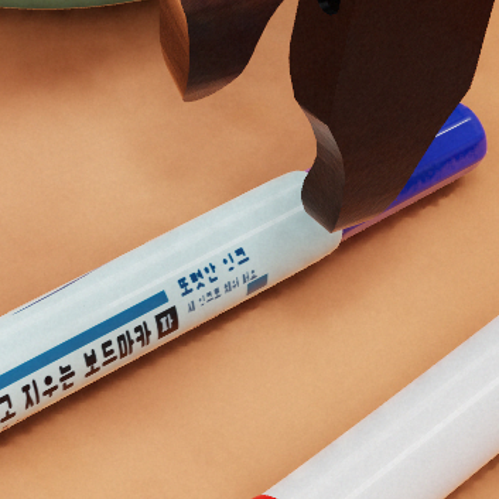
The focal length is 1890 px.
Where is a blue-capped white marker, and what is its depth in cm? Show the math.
Position in the image: (12, 373)
Edges: (56, 288), (104, 375)
Size in pixels = √((104 - 56)² + (375 - 288)²) = 99 px
True size ≈ 1.7 cm
Distance from the camera = focal length · true size / size in pixels = 1890 · 1.7 / 99 = 32.5 cm
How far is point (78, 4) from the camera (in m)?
0.39
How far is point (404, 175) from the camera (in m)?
0.30
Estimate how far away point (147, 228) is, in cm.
35.1
